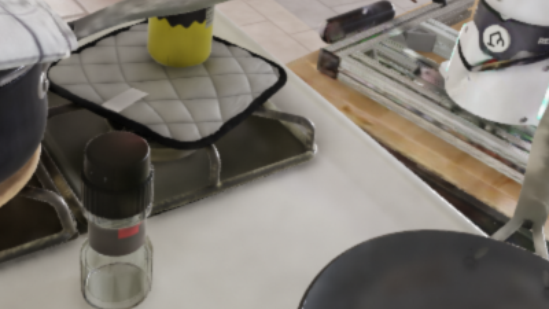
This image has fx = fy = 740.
Question: How far off is the clear grinder at column 117, row 269 from whoever took this picture?
A. 18.9 in B. 9.0 in
Answer: A.

Question: Verify: the grey potholder at column 106, row 66 has smaller depth from the camera than the point at column 113, row 143.
A. No B. Yes
Answer: A.

Question: How far does the camera sit from the point at column 47, row 181?
A. 23.0 in B. 32.8 in
Answer: A.

Question: Let me know the depth of the point at column 135, row 102.
A. 6.2 in B. 12.2 in C. 3.1 in D. 24.3 in
Answer: D.

Question: Am I right that the point at column 6, row 231 is closer to the camera than the point at column 191, row 165, or not?
A. No B. Yes
Answer: B.

Question: What is the true 3D distance from the grey potholder at column 106, row 66 to the clear grinder at column 117, row 269?
A. 9.2 in B. 2.9 in C. 16.4 in D. 5.2 in
Answer: A.

